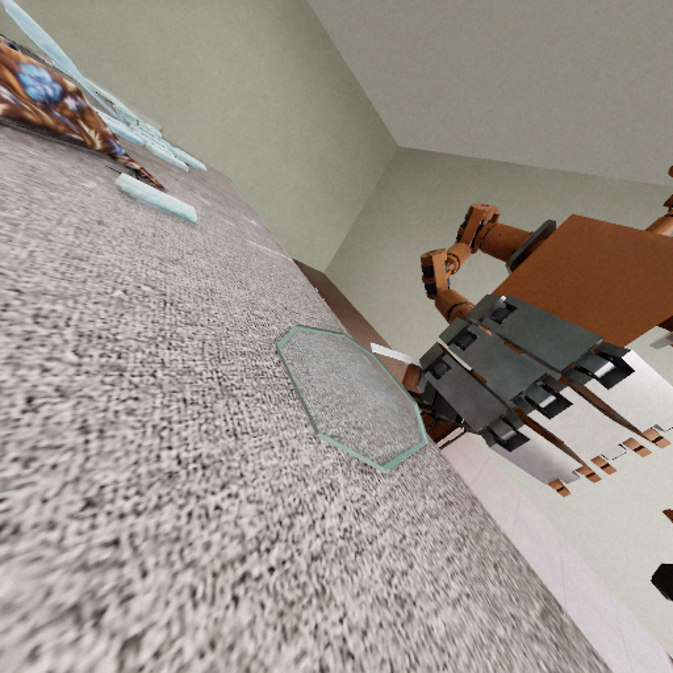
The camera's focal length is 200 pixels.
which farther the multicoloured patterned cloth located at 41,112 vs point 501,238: Point 501,238
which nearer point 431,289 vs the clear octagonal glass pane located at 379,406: The clear octagonal glass pane located at 379,406
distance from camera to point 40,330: 3 inches
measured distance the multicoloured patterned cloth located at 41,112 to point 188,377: 14 inches
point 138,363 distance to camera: 4 inches
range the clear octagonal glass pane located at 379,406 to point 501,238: 33 inches
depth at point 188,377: 4 inches
